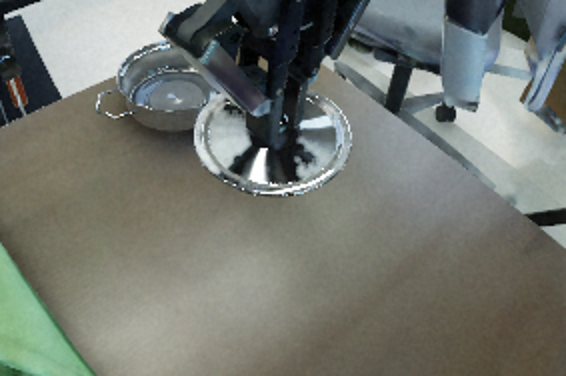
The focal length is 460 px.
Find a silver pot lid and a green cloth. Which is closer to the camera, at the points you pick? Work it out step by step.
Silver pot lid: at (243, 159), depth ≈ 27.4 cm
Green cloth: at (31, 349), depth ≈ 22.1 cm
Compare the depths: 22.1 < 27.4
Closer to the camera: green cloth
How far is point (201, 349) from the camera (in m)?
0.251
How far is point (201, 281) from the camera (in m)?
0.284
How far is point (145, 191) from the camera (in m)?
0.331
